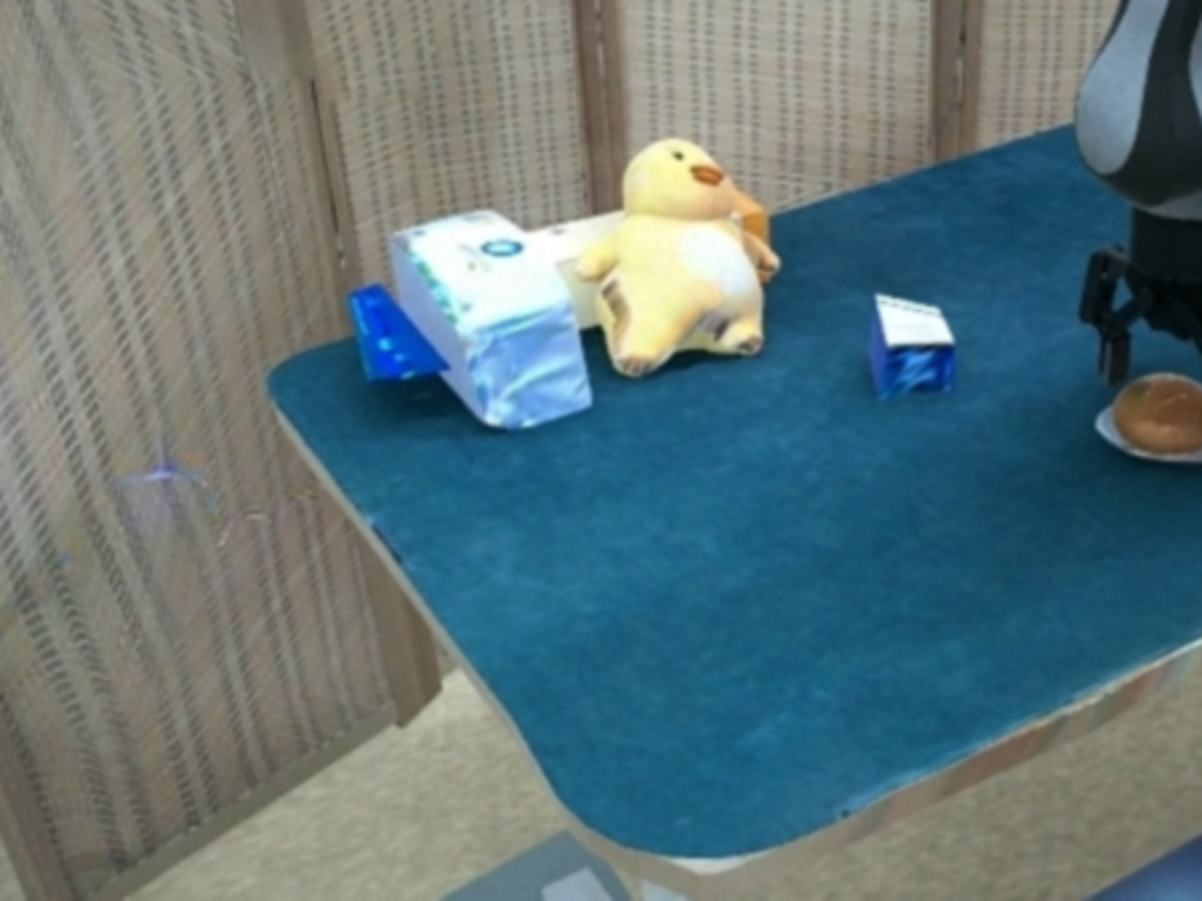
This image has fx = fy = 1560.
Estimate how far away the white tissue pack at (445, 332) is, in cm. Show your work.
Actual span ≈ 18.0 cm
Opposite edges: (360, 354), (572, 301)
Span in pixels = sqrt((572 - 360)^2 + (354 - 301)^2) = 219 px
Distance = focal length * actual span / span in pixels = 1560 * 18.0 / 219 = 128.2 cm
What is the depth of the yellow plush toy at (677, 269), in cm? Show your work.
Actual span ≈ 17.7 cm
Opposite edges: (630, 163), (713, 351)
Span in pixels = sqrt((713 - 630)^2 + (351 - 163)^2) = 206 px
Distance = focal length * actual span / span in pixels = 1560 * 17.7 / 206 = 134.0 cm
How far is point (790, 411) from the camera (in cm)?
122.2
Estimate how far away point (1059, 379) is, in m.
1.232
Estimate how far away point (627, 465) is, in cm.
117.2
